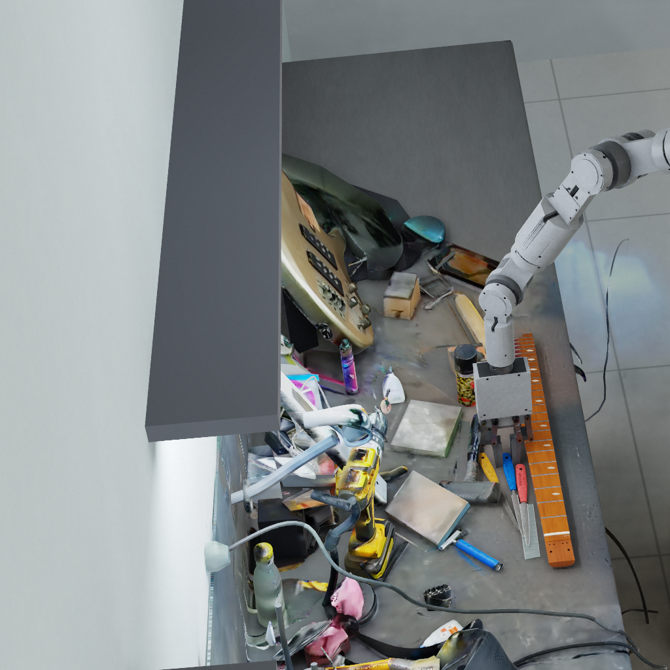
the dark cable at (386, 585) vs the blue handled file at (508, 468) nearer - the dark cable
the point at (228, 315) camera distance - 2.1 meters
the point at (507, 482) distance to camera - 2.9 meters
the blue handled file at (508, 468) → the dark cable at (386, 585) length - 0.6 meters
the point at (306, 411) distance from lens - 2.8 meters
